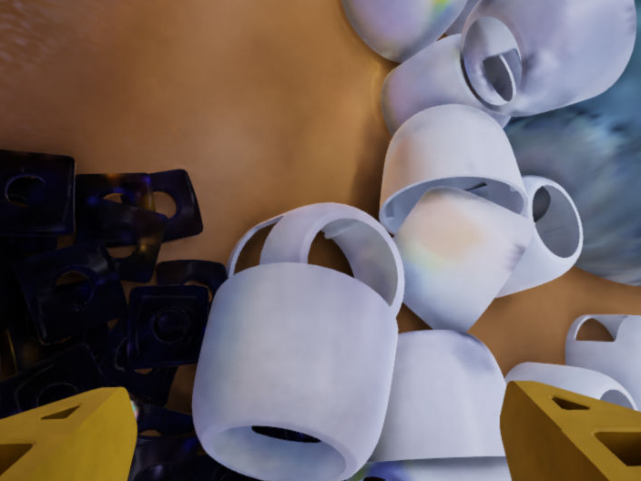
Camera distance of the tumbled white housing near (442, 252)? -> Approximately 7.1 in.
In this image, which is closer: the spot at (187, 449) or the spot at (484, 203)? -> The spot at (187, 449).
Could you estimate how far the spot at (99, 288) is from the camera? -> Approximately 5.9 in.
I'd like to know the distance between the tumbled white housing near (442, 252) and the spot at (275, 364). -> Approximately 3.6 in.
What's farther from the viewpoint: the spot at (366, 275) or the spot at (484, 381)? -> The spot at (366, 275).
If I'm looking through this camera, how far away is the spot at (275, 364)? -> Approximately 4.7 in.
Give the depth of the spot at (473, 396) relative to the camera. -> Approximately 6.2 in.
